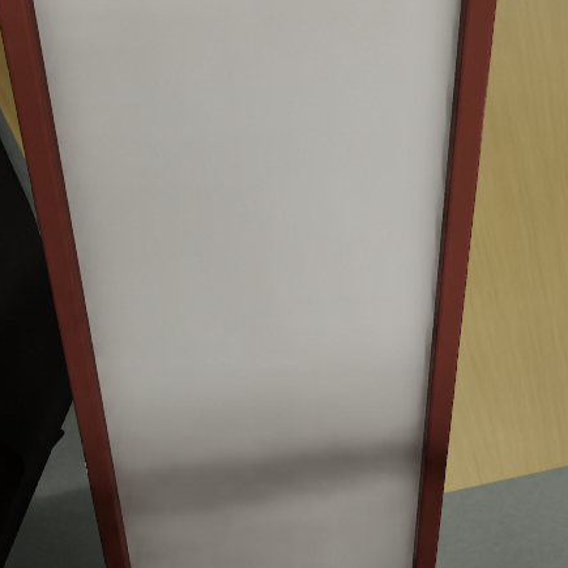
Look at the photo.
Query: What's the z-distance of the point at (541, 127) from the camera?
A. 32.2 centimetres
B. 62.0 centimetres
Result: A
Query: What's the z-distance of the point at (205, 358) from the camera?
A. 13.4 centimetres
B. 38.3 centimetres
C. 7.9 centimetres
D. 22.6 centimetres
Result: C
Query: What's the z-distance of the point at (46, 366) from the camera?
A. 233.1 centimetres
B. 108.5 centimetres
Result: B
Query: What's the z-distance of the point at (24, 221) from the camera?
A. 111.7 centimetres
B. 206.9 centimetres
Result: A
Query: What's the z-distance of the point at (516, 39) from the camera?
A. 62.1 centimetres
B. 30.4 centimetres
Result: B
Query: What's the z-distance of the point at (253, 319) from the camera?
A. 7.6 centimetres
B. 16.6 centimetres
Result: A
